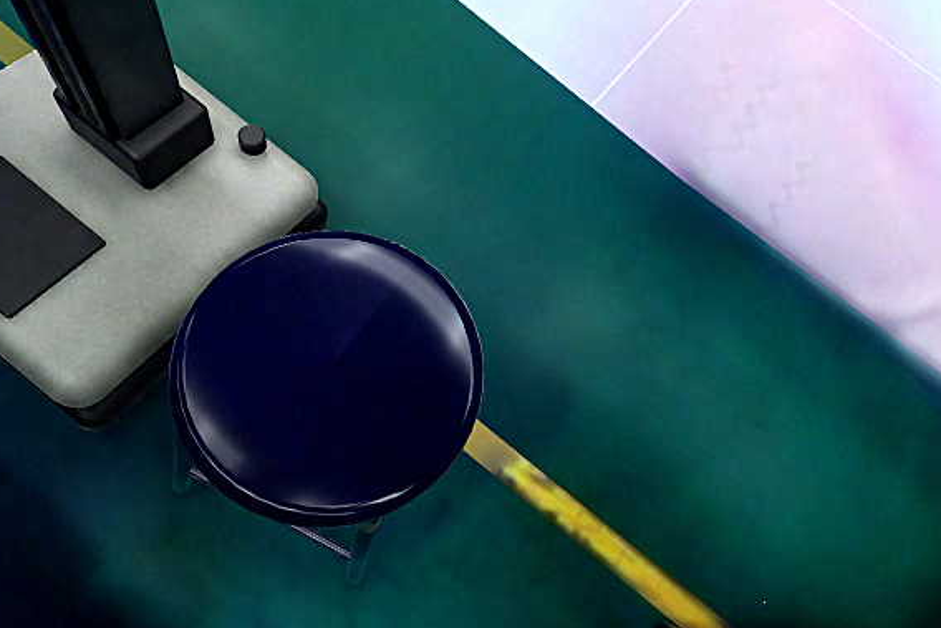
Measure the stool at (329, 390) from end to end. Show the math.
Actual size ~ 30.6 cm
Opposite edges: (185, 313), (455, 458)
Apparent size = sqrt((455 - 185)**2 + (458 - 313)**2) = 306 px
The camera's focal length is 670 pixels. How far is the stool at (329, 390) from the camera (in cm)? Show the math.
Depth = focal length * actual size / apparent size = 670 * 30.6 / 306 = 67.0 cm
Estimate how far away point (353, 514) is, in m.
0.635
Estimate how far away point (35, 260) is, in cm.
88.8
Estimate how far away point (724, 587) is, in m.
1.137
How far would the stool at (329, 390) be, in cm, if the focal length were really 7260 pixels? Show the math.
Depth = focal length * actual size / apparent size = 7260 * 30.6 / 306 = 726.0 cm
